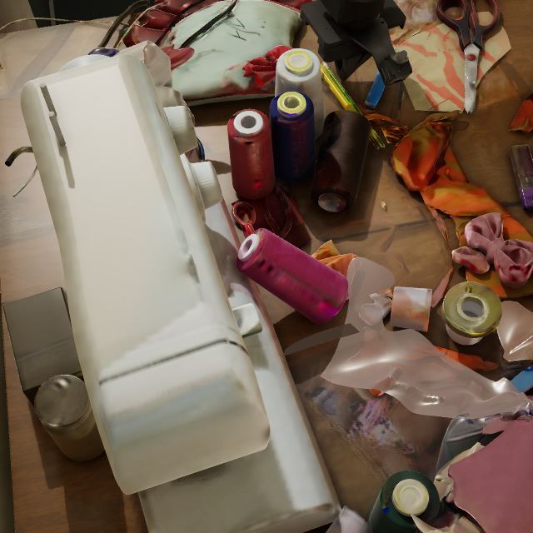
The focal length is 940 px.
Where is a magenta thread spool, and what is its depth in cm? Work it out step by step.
Pixel: (292, 266)
Endpoints: (243, 242), (341, 307)
Apparent size = √((341 - 243)² + (307 - 242)²) = 118 px
True size ≈ 11.7 cm
Distance from the camera = focal length · true size / apparent size = 940 · 11.7 / 118 = 93.2 cm
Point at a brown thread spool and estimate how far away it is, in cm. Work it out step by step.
Pixel: (327, 189)
Endpoints: (330, 211), (350, 110)
Apparent size = √((350 - 330)² + (211 - 110)²) = 103 px
True size ≈ 11.5 cm
Distance from the camera = focal length · true size / apparent size = 940 · 11.5 / 103 = 105.0 cm
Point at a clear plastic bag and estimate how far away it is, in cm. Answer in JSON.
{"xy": [452, 396], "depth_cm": 89.5}
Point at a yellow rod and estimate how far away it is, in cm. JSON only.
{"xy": [326, 76], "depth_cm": 111.8}
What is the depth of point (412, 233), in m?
1.019
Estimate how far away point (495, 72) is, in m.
1.122
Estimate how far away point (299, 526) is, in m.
0.834
